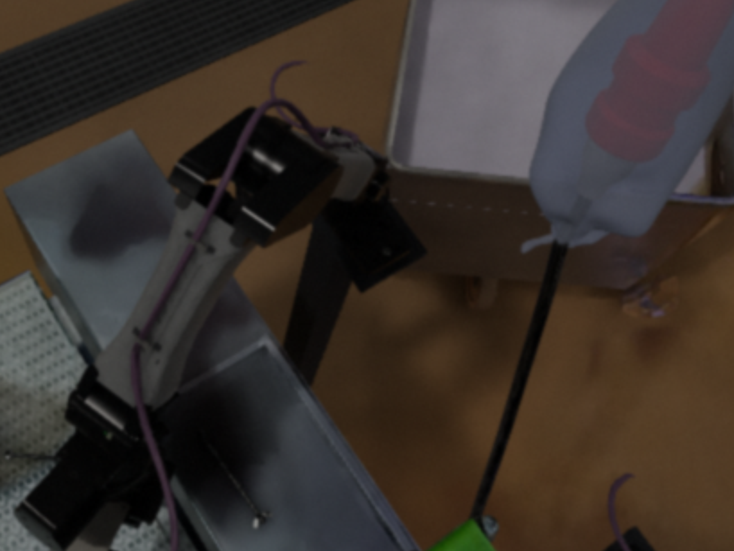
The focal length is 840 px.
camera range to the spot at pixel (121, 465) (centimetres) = 72.9
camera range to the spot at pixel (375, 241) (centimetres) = 103.6
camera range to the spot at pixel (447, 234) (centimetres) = 178.5
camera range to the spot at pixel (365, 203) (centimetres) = 101.6
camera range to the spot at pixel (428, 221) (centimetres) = 172.8
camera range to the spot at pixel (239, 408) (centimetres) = 96.6
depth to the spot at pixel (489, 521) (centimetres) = 47.0
